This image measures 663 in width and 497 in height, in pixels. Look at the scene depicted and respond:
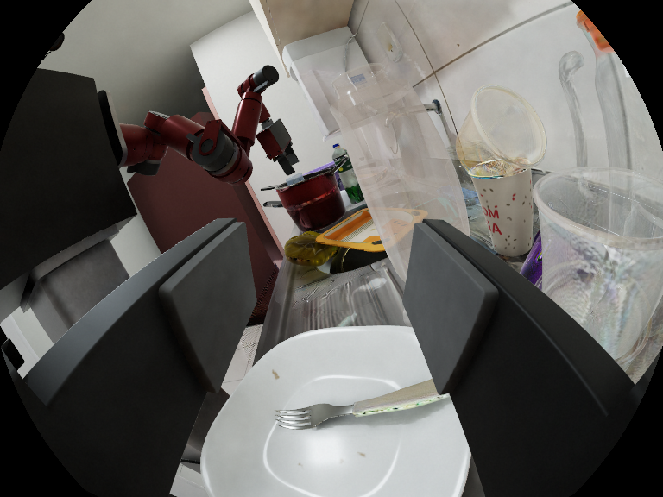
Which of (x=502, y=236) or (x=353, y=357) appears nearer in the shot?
(x=353, y=357)

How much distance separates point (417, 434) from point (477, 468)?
147 millimetres

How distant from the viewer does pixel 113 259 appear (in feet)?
0.820

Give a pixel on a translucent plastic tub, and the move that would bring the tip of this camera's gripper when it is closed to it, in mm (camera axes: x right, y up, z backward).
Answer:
(501, 147), offset (234, 144, -178)

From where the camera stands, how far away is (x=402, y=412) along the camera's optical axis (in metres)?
0.153

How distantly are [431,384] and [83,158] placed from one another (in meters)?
0.511

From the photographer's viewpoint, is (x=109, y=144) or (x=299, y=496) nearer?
(x=299, y=496)

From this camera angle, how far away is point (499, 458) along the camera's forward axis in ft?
0.063

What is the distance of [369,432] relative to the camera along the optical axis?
14.7 cm

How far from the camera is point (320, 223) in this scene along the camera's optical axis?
687mm

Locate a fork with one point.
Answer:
[369, 405]

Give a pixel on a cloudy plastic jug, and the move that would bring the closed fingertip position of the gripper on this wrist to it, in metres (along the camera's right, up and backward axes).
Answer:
(410, 162), offset (0.068, 0.078, -0.119)

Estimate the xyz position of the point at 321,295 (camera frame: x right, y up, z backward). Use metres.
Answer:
(-0.016, -0.076, -0.378)

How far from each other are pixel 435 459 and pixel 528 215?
0.883ft

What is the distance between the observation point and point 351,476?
11.5 centimetres

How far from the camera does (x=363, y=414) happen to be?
15.0cm

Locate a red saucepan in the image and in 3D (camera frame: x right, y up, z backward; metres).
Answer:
[331, 203], at (-0.001, 0.130, -0.674)

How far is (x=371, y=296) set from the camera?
32.5 cm

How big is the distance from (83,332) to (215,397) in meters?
0.449

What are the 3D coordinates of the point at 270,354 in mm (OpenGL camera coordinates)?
(-69, -120, -246)

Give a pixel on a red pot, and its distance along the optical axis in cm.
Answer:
[312, 193], 64.3 cm

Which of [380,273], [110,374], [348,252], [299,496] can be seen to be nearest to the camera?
[110,374]

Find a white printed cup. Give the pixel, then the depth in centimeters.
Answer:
(514, 211), 21.6 centimeters
